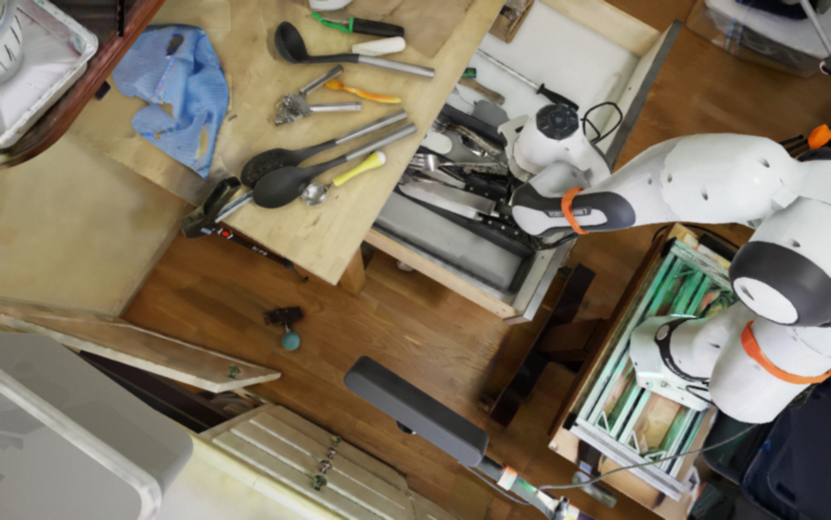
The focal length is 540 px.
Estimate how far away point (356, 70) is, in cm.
111.2
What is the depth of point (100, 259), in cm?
157.0
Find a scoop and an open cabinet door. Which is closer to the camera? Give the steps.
Scoop: at (310, 192), depth ≈ 105.4 cm
Open cabinet door: at (243, 373), depth ≈ 143.8 cm
Compare the depths: 105.4 < 143.8
Answer: scoop
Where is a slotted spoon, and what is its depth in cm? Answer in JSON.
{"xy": [373, 126], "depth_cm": 106.5}
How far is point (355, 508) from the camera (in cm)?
113.9
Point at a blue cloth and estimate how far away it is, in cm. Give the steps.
Pixel: (190, 88)
Endpoints: (148, 140), (212, 47)
Size in the image = √((212 - 148)² + (140 - 47)²) = 113 px
Real size ≈ 22.7 cm
Depth = focal length × real size / size in the image = 540 × 22.7 / 113 = 108.5 cm
